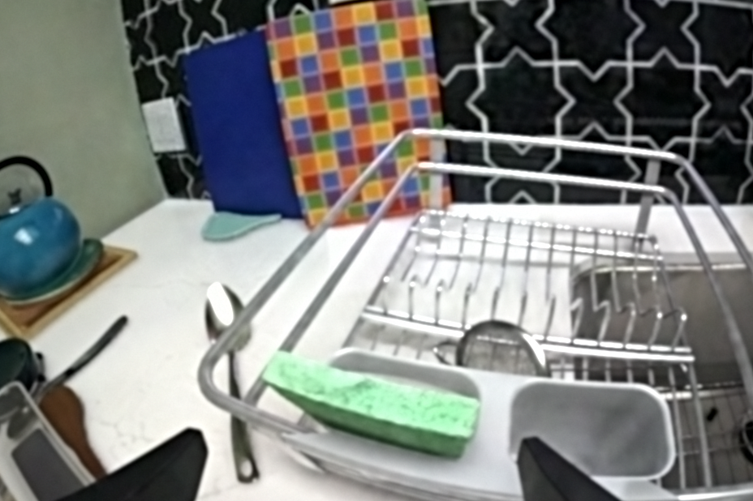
[request] Determine whether the small metal strainer at column 478, row 331 is positioned to the right of the gripper in the frame. Return a boolean.
[reply] true
[request] how far left-right is the silver wire dish rack at column 280, row 426 relative to the hand
[reply] left by 0.040 meters
[request] How long is a straight line from the fingertips to the surface at column 58, row 428?
[reply] 0.378 meters
